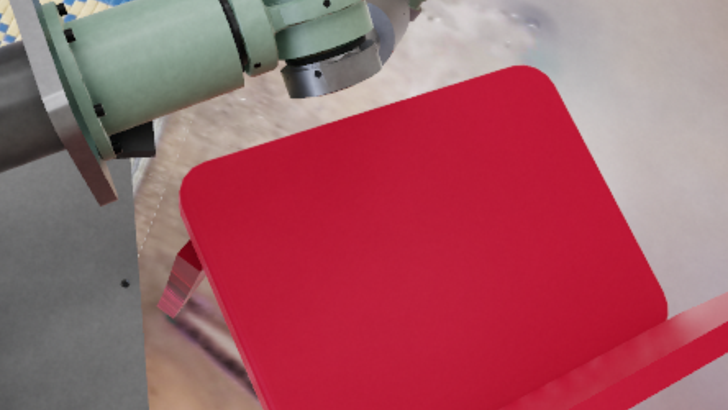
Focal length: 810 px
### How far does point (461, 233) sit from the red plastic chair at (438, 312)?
Approximately 97 millimetres.

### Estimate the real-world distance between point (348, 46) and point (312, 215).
Approximately 246 millimetres.

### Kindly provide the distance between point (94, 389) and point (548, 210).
Approximately 524 millimetres.

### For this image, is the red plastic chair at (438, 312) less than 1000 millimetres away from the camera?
Yes.

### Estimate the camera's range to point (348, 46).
Approximately 656 millimetres.

